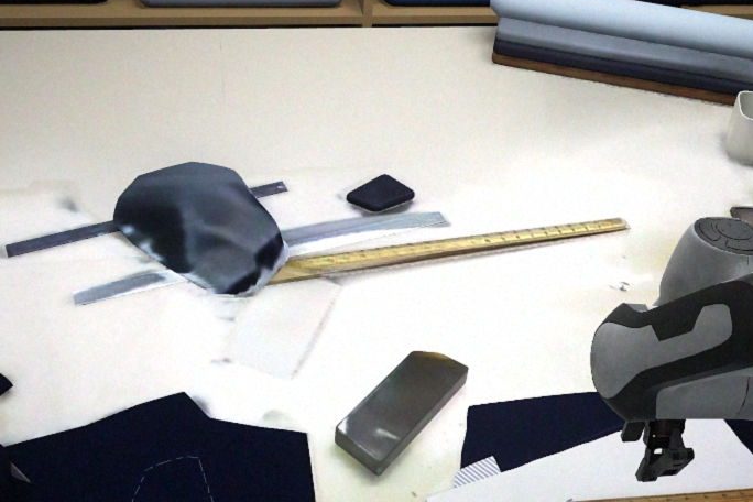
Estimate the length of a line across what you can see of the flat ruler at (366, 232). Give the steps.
Actual span ≈ 26.4 cm
Edge pixels: (289, 250), (442, 216)
Span in the image = sqrt((442 - 289)^2 + (250 - 216)^2) = 157 px
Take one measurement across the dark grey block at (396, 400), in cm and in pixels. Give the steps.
Actual span ≈ 8.1 cm
Edge pixels: (378, 384), (425, 427)
Span in the image = sqrt((425 - 378)^2 + (427 - 384)^2) = 64 px
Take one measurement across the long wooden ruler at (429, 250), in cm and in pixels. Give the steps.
Actual span ≈ 59.2 cm
Edge pixels: (277, 273), (625, 221)
Span in the image = sqrt((625 - 277)^2 + (273 - 221)^2) = 352 px
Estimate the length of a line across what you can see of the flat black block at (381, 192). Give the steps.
Actual span ≈ 9.5 cm
Edge pixels: (353, 203), (403, 184)
Span in the image = sqrt((403 - 353)^2 + (203 - 184)^2) = 53 px
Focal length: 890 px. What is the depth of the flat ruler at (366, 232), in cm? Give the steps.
Depth = focal length * actual span / span in the image = 890 * 26.4 / 157 = 149.7 cm
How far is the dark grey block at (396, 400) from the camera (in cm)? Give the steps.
Depth = focal length * actual span / span in the image = 890 * 8.1 / 64 = 112.6 cm
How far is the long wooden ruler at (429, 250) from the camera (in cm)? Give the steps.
Depth = focal length * actual span / span in the image = 890 * 59.2 / 352 = 149.7 cm
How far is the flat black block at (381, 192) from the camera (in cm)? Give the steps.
Depth = focal length * actual span / span in the image = 890 * 9.5 / 53 = 159.5 cm
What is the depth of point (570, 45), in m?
1.84
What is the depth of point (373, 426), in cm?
110.6
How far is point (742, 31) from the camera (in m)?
1.82
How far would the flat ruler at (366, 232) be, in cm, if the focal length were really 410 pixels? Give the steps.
Depth = focal length * actual span / span in the image = 410 * 26.4 / 157 = 68.9 cm
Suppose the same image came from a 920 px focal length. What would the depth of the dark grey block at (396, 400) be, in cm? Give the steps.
Depth = focal length * actual span / span in the image = 920 * 8.1 / 64 = 116.4 cm
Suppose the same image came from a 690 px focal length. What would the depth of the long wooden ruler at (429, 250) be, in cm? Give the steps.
Depth = focal length * actual span / span in the image = 690 * 59.2 / 352 = 116.0 cm
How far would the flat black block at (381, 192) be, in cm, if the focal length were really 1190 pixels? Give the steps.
Depth = focal length * actual span / span in the image = 1190 * 9.5 / 53 = 213.3 cm
